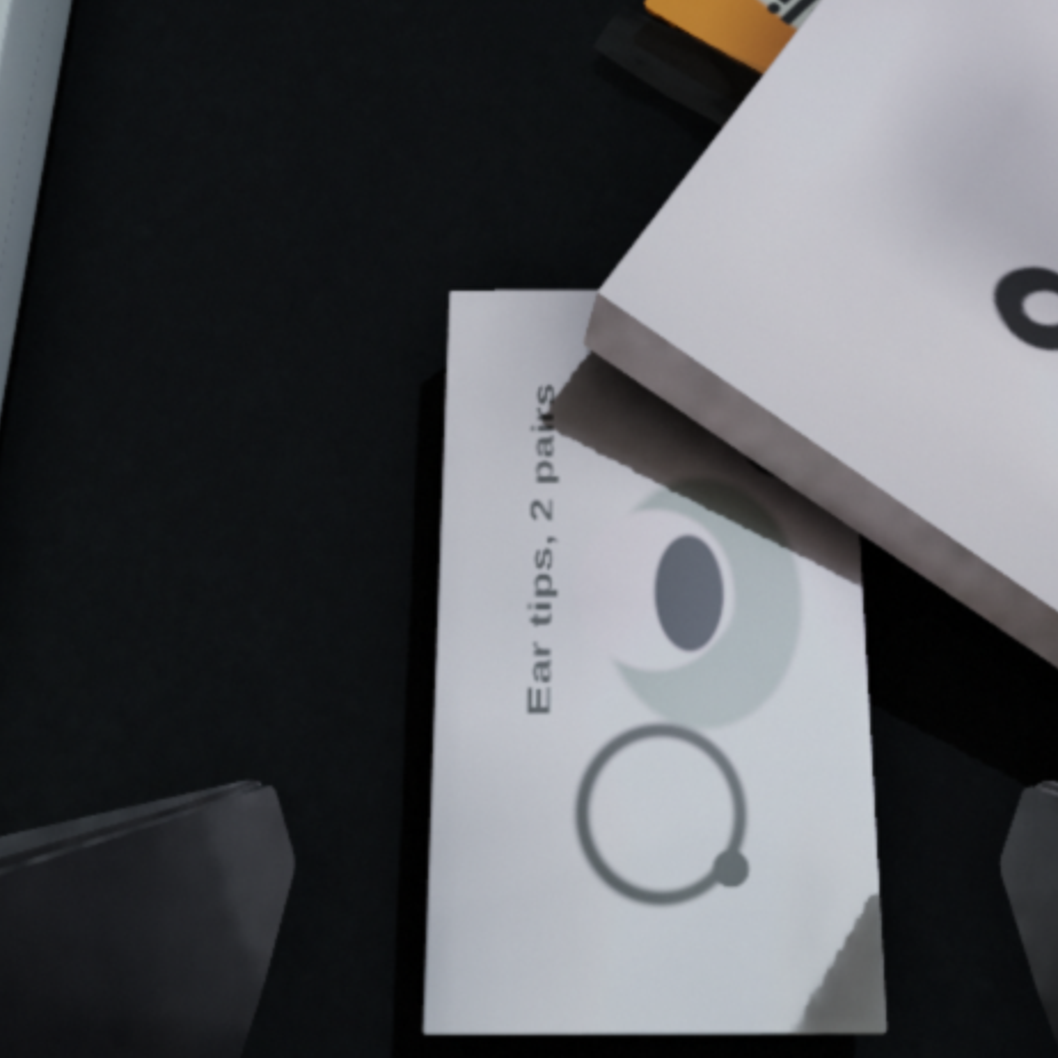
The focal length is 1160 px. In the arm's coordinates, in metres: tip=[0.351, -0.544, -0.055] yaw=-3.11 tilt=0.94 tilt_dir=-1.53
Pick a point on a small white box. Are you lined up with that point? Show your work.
Small white box: pixel (731, 862)
Going straight down, the gripper lands at: (644, 832)
Offset right in the image ≈ 0.010 m
Offset up in the image ≈ -0.003 m
Image right, in the arm's axes = (cos(yaw), sin(yaw)) = (cos(-3.11), sin(-3.11)) = (-1.000, -0.032)
Image up, in the arm's axes = (-sin(yaw), cos(yaw)) = (0.032, -1.000)
Move = offset right × image right + offset up × image up = 0.010 × (-1.000, -0.032) + (-0.003) × (0.032, -1.000) = (-0.010, 0.003) m
New position = tip + move = (0.351, -0.544) + (-0.010, 0.003) = (0.341, -0.541) m
Length of the move = √((-0.010)² + 0.003²) = 0.010 m
Lined up (within 0.02 m)? 0.010 < 0.02, so yes
